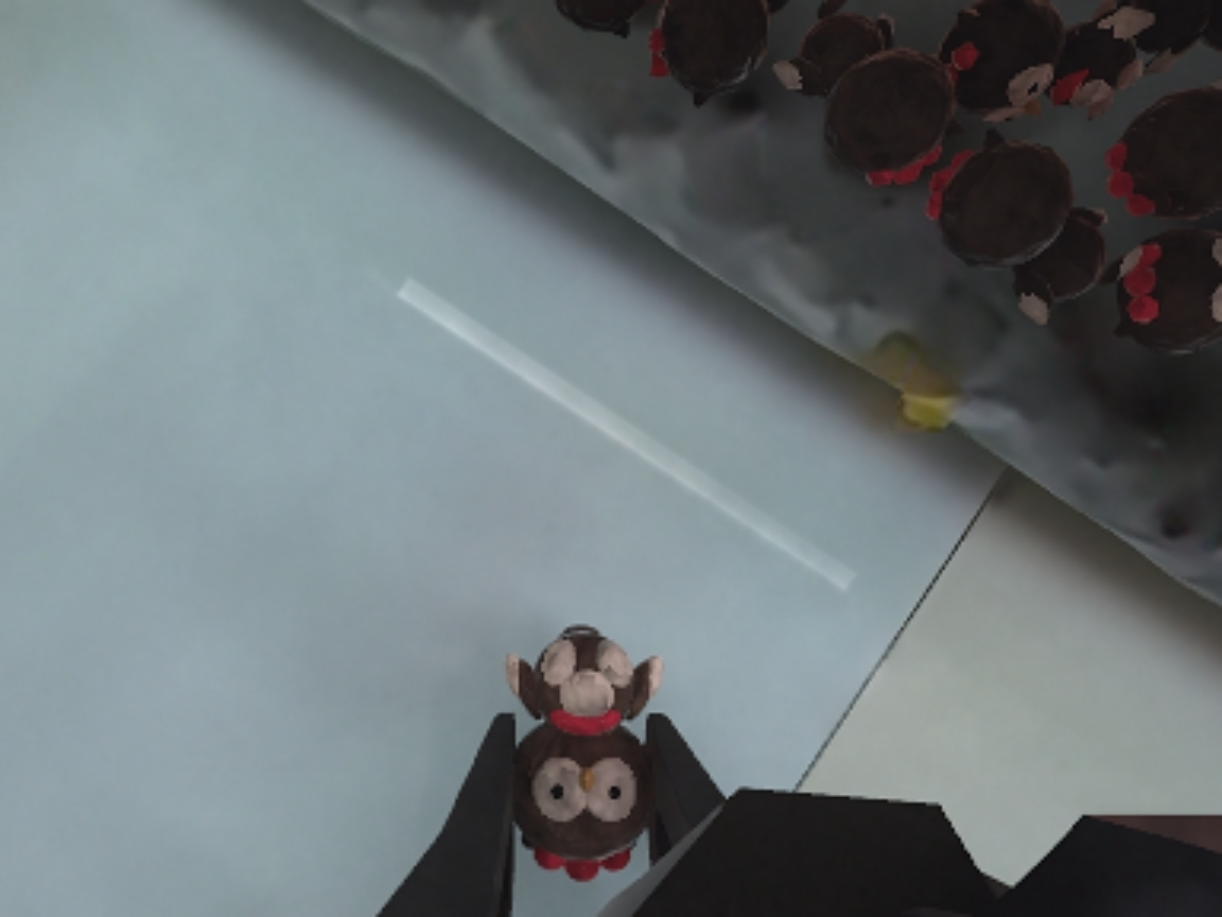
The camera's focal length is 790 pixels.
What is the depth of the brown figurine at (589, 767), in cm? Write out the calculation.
Actual size ≈ 3.8 cm
Edge pixels: (581, 624), (596, 875)
Size in the image = √((596 - 581)² + (875 - 624)²) = 251 px
Distance = focal length × actual size / size in the image = 790 × 3.8 / 251 = 12.0 cm
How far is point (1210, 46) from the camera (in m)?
0.162
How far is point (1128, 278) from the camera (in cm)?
15.0
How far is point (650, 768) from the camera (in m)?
0.125
